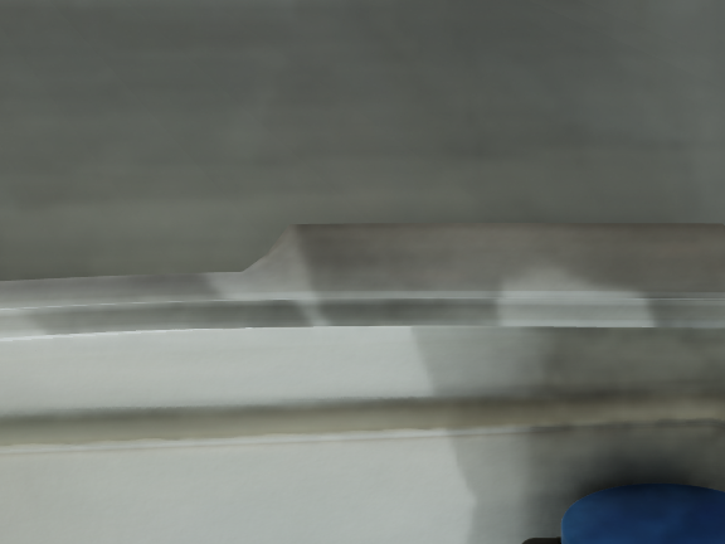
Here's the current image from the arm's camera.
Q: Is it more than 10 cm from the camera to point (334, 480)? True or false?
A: true
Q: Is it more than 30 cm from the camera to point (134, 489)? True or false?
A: false
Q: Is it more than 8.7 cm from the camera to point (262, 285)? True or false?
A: true
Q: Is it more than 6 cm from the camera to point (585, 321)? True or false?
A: true
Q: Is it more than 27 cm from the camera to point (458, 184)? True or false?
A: false
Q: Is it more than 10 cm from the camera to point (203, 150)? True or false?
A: true
